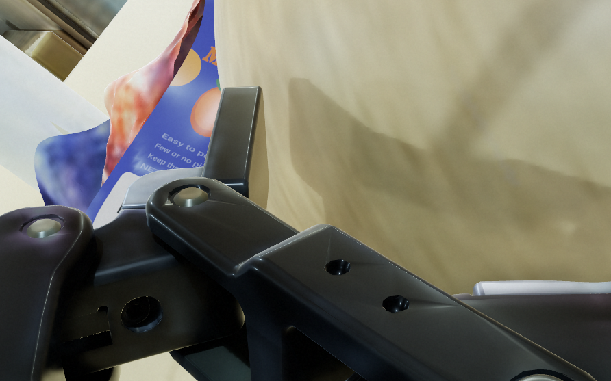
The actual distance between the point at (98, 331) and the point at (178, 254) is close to 15 millimetres.
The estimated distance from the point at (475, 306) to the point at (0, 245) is 58 millimetres.
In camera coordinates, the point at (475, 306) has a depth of 97 millimetres.
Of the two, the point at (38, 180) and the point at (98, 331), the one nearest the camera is the point at (98, 331).
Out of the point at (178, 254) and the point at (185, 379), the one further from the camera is the point at (185, 379).
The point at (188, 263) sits 113 millimetres from the camera.
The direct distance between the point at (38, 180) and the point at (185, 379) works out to 156 millimetres.
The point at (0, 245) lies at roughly 106 millimetres from the camera.
